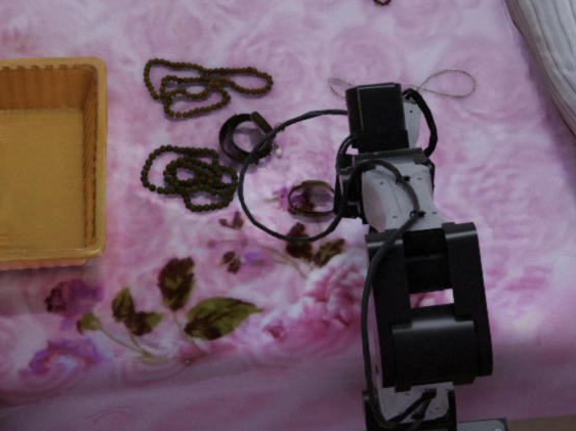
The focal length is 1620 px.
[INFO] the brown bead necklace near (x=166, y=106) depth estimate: 1.92 m
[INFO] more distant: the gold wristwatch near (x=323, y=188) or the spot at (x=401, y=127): the gold wristwatch near (x=323, y=188)
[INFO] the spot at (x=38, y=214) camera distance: 1.84 m
